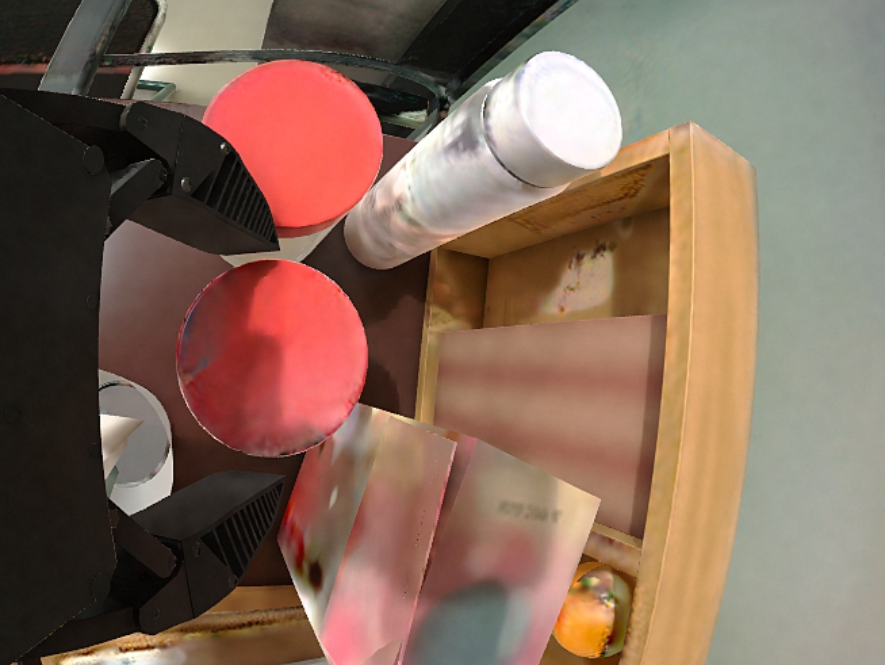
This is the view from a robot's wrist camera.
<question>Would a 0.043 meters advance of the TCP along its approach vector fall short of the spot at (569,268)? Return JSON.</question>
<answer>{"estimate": true}</answer>
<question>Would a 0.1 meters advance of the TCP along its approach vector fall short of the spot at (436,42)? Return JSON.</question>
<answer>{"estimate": true}</answer>
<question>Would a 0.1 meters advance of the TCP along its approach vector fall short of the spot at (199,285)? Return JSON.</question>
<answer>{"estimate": false}</answer>
